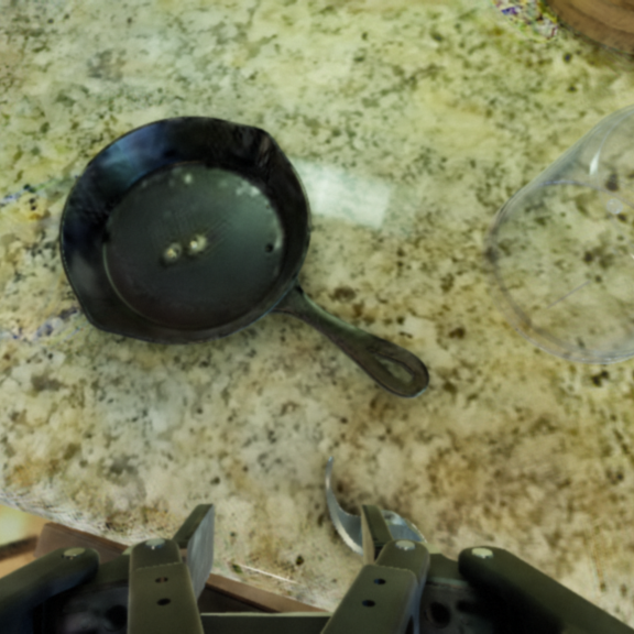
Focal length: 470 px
Calculate the end-effector-frame translation, excluding approach, that aligns the gripper with the small black skillet located at [141, 257]. (Unit: cm)
Answer: left by 10.6 and up by 13.1
Should the end effector go left or right so it's aligned with the food processor blades located at [348, 525]?
Answer: right
Lateral offset, tool tip to the surface at [13, 225], in cm?
Answer: left by 19.9
Left or right of the gripper: the surface at [184, 408]?
Answer: left
how far the surface at [142, 80] from gripper fingers
(Unit: cm) Just the number.
Answer: 34.9
What is the depth gap between the gripper fingertips and the small black skillet located at [141, 257], along the approach direction only, in cm? Just the number.
Answer: 13.7
on the wrist cam picture how far up or down is the surface at [13, 225] from where the fingers aim
(Unit: cm)
Answer: up by 15.5
I'm the arm. In my wrist camera, how far is the surface at [184, 408] above or below where I'm pointing, in cm?
Answer: up by 3.1
